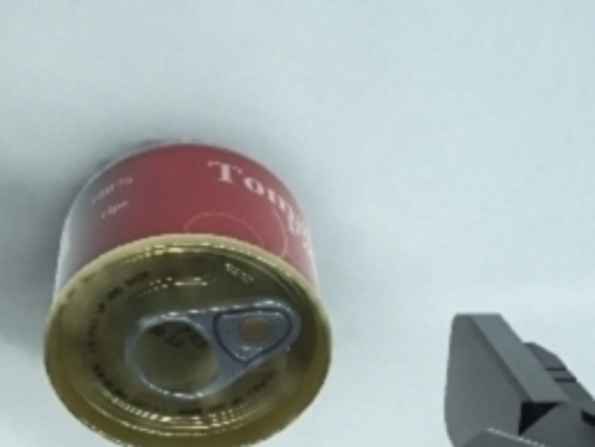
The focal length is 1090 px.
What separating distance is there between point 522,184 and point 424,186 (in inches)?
0.77

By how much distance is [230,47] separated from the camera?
8.08 inches

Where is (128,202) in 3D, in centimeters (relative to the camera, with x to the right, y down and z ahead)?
(-3.1, -0.4, 19.7)

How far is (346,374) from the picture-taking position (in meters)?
0.256

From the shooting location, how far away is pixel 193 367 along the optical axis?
0.205m

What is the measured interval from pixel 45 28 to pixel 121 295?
51 mm

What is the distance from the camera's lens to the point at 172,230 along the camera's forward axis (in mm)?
187

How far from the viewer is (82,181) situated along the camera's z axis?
0.219 meters

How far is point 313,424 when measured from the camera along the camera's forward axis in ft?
0.867

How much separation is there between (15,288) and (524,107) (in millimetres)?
111

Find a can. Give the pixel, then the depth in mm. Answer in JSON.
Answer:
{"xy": [165, 295], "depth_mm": 194}

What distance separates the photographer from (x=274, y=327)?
0.197m

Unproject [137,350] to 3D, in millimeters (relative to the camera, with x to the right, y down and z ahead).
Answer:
(-30, 24, 201)

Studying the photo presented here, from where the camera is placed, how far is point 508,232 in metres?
0.236
